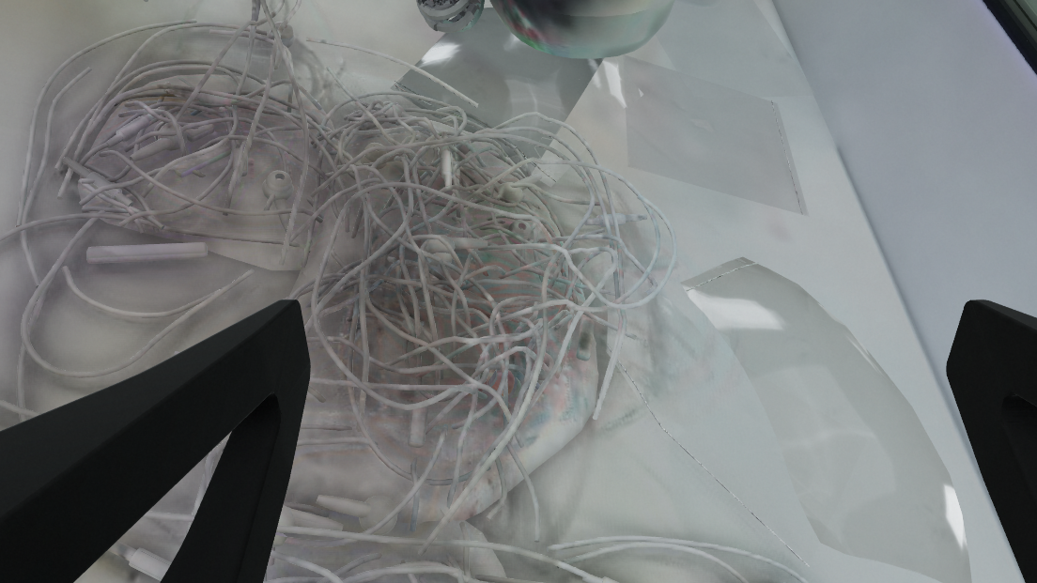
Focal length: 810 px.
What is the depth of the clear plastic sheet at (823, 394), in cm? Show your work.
Physical span ≈ 15.6 cm
Edges: (751, 260), (920, 574)
Apparent span = sqrt((920 - 751)^2 + (574 - 260)^2) = 357 px
Depth = focal length * physical span / apparent span = 810 * 15.6 / 357 = 35.4 cm
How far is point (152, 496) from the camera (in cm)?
7.8
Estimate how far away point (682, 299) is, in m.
0.399
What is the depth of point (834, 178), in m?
0.514
